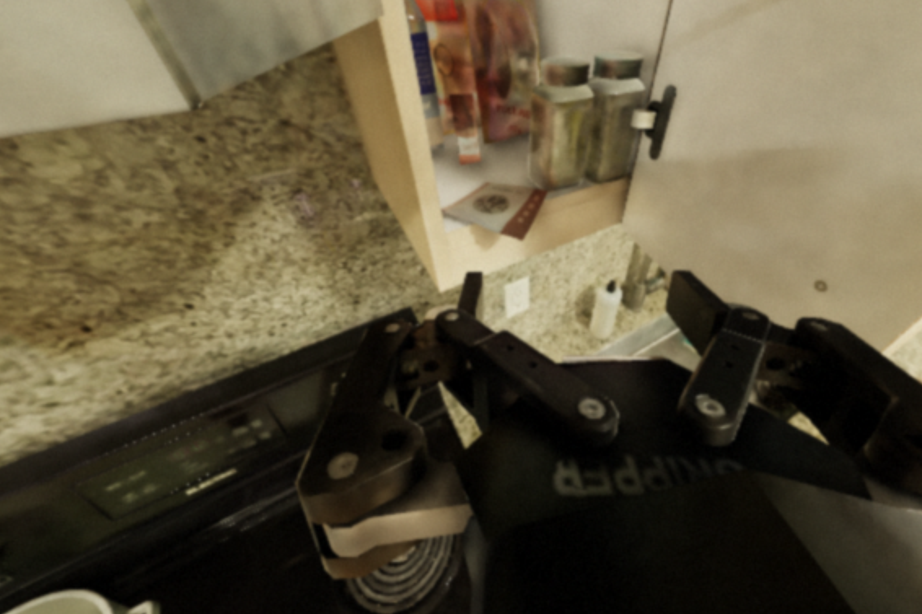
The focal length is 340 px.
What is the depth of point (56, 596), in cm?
47.5
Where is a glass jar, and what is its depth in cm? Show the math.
Position in the image: (549, 171)
Endpoints: (557, 190), (563, 86)
Apparent size = sqrt((563 - 557)^2 + (190 - 86)^2) = 104 px
Physical size: about 9.6 cm
Distance = focal length * physical size / apparent size = 340 * 9.6 / 104 = 31.4 cm
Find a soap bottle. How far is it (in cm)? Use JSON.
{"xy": [603, 311], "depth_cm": 93.2}
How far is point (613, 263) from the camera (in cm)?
100.6
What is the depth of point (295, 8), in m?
0.10
